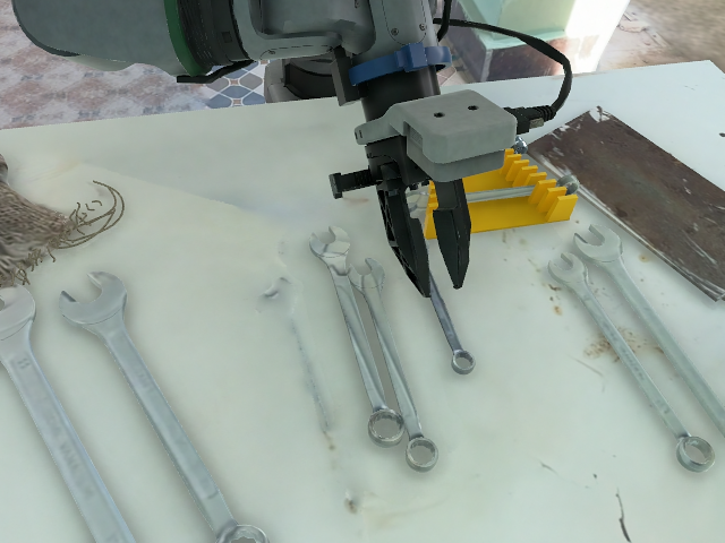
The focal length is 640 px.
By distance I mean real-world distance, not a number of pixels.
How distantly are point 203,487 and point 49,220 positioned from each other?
236mm

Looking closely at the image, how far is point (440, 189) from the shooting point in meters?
0.418

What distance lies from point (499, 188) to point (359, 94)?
168 millimetres

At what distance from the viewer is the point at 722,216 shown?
0.491m

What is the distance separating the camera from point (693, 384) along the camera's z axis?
396 millimetres

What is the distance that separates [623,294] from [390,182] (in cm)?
18.6

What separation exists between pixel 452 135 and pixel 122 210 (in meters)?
0.266

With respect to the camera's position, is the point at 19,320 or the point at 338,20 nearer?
the point at 338,20

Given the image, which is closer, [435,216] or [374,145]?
[374,145]

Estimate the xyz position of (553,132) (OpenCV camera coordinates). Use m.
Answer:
(0.162, -0.118, 0.544)

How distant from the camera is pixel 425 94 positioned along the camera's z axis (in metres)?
0.377

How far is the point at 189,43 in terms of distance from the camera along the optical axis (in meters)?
0.364

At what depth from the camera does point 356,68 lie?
14.57 inches

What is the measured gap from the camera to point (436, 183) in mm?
420

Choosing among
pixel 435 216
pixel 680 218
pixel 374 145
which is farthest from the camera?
pixel 680 218

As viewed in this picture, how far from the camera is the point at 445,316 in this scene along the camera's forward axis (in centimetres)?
42.0

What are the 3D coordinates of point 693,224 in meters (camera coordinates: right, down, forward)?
(0.251, -0.036, 0.484)
